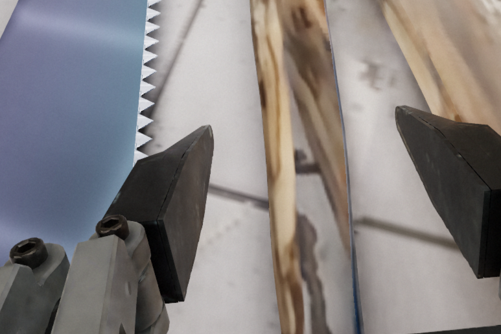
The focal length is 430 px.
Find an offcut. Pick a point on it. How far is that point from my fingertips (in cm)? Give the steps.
Where the fingertips would meet: pixel (302, 121), depth ~ 13.9 cm
Offcut: pixel (286, 11), depth ~ 16.1 cm
Ahead = object depth - fingertip depth = 16.1 - 13.9 = 2.2 cm
Right of the fingertips ~ -0.4 cm
Down from the fingertips ~ -4.1 cm
Distance = sqrt(ahead**2 + right**2 + down**2) = sqrt(2.2**2 + (-0.4)**2 + (-4.1)**2) = 4.7 cm
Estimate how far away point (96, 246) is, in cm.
6.1
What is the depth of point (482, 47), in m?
0.146
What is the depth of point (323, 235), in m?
0.125
